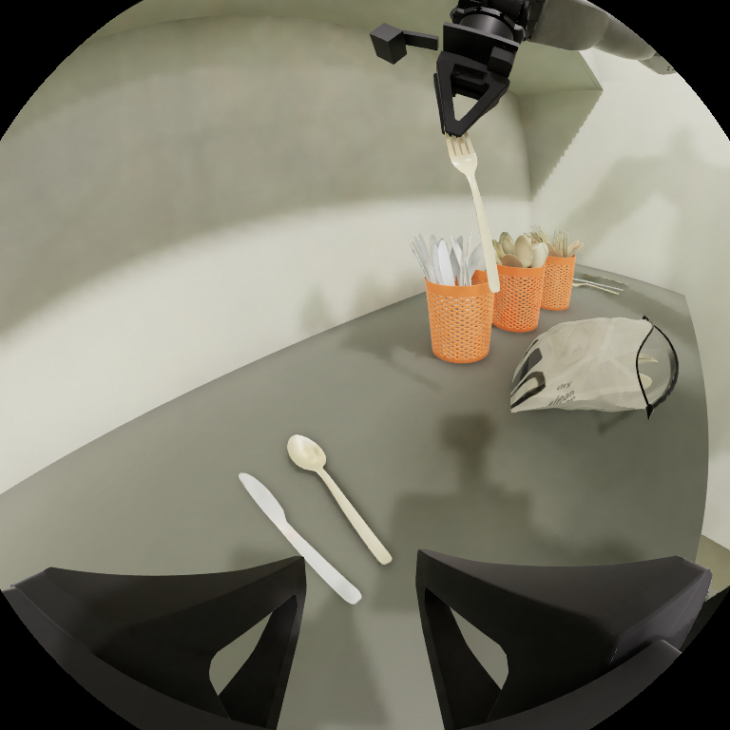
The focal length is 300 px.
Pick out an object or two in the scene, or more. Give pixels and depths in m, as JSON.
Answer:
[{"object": "orange cup", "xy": [463, 291], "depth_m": 0.320}, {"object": "knife", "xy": [333, 574], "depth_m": 0.166}, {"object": "fork", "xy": [468, 165], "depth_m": 0.209}, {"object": "pouch", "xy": [611, 378], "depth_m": 0.185}, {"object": "spoon", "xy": [302, 445], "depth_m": 0.281}]

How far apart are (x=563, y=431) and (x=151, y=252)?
0.547 m

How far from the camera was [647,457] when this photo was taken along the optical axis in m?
0.181

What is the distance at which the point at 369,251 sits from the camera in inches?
21.08

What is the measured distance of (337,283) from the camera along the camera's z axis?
520 mm

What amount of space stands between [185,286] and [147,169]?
0.618 feet

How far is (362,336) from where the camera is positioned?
49.1cm

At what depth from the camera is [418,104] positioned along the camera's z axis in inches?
18.22

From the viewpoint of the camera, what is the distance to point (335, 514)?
0.700ft

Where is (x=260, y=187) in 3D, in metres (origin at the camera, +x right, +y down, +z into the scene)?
(-0.159, -0.271, 0.376)

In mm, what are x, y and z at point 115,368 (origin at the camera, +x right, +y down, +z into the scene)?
(-371, 5, 329)

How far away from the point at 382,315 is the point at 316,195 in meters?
0.257

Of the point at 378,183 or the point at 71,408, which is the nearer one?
the point at 71,408

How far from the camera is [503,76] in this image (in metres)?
0.146

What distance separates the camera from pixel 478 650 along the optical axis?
10.5 cm

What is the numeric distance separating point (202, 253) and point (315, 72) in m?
0.377

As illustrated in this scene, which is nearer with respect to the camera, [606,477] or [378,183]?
[606,477]

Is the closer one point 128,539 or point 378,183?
point 128,539
